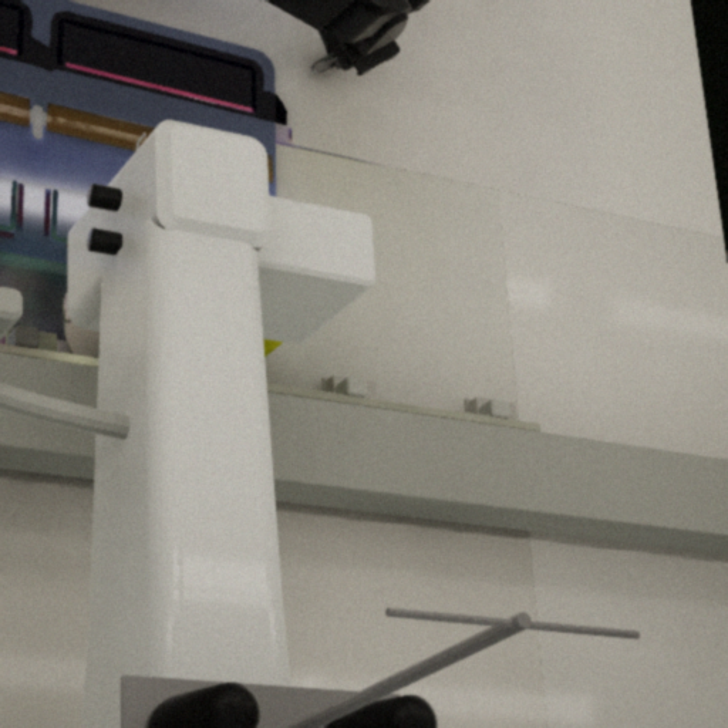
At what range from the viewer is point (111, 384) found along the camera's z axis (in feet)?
6.24

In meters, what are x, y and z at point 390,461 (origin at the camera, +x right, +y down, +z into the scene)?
(0.030, 0.113, 2.255)

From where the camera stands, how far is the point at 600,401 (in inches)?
100.19

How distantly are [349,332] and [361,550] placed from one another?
28.1cm

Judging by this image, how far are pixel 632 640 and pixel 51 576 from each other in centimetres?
75.9

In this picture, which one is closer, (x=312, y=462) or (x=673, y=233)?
(x=312, y=462)

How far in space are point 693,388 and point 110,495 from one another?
1.04 metres

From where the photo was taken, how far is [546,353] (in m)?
2.53

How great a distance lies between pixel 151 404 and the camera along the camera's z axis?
5.912 feet

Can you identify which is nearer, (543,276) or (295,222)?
(295,222)

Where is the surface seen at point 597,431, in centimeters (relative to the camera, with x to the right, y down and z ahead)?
(30.3, 8.8, 252.4)

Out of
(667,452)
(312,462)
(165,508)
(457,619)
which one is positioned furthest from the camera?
(667,452)

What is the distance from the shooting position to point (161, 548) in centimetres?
173.8

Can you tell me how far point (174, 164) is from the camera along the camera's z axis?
6.197 ft

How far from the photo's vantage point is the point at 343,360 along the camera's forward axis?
7.779ft

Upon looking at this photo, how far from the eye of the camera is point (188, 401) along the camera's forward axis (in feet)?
5.92

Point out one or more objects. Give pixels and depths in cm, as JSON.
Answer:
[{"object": "metal machine rail", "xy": [495, 481], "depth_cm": 231.8}]

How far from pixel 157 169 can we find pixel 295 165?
571 mm
